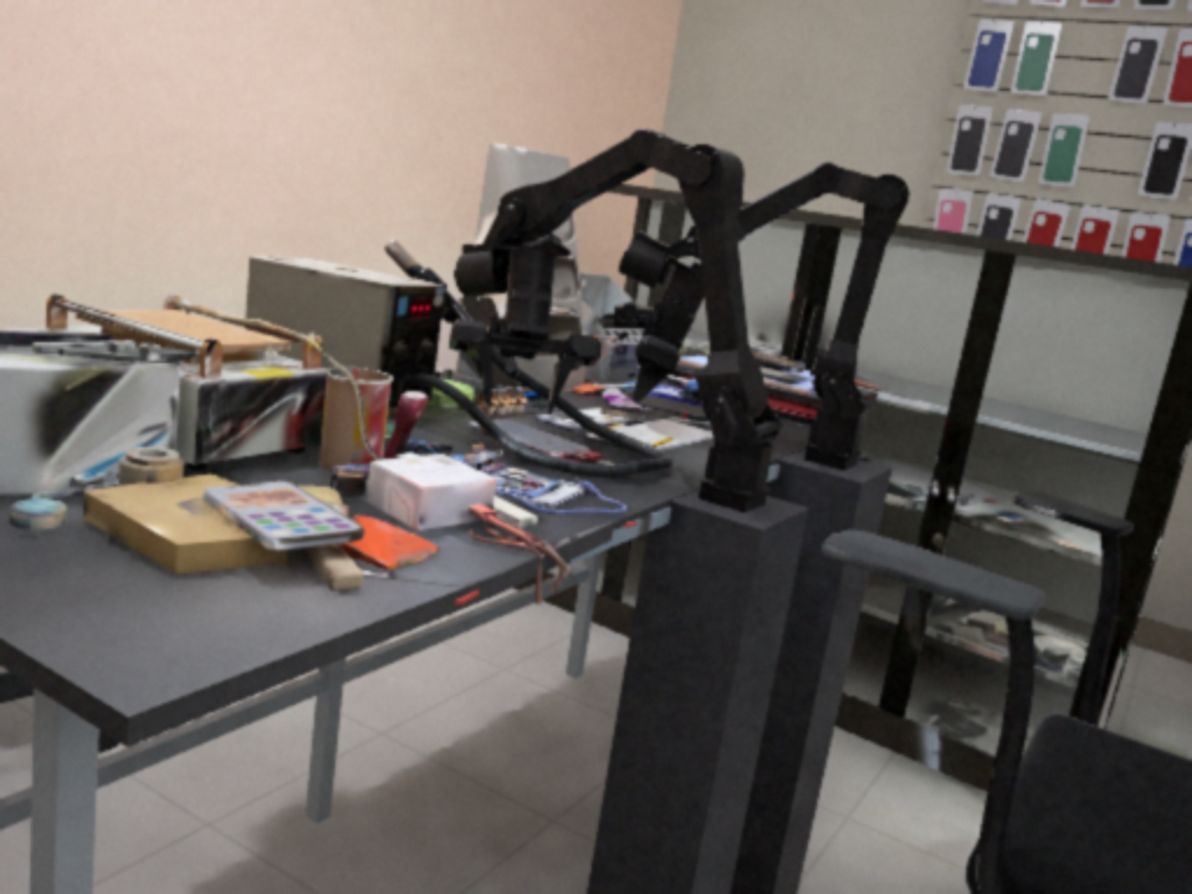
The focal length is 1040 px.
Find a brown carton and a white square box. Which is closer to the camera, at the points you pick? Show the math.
Brown carton: pixel (171, 541), depth ≈ 80.1 cm
White square box: pixel (403, 492), depth ≈ 98.6 cm
Comparison: 80.1 < 98.6
Answer: brown carton
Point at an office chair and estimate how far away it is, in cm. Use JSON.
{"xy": [1093, 792], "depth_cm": 126.1}
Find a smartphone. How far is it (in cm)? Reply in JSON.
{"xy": [259, 515], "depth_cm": 85.3}
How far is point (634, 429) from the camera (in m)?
1.494
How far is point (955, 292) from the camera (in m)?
2.514
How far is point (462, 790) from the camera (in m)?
1.867
